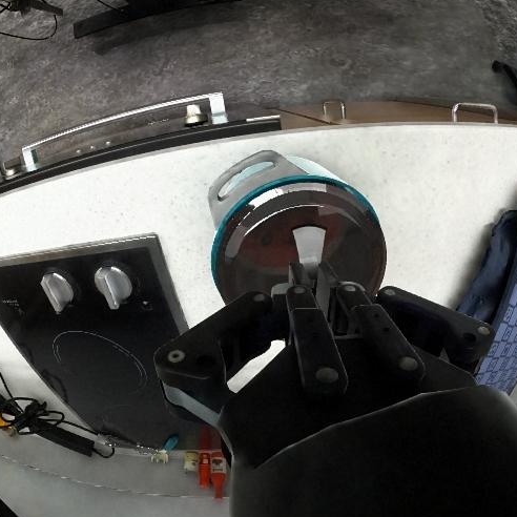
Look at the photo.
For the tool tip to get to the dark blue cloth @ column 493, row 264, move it 25.4 centimeters to the right, 3.6 centimeters down and 7.9 centimeters forward.
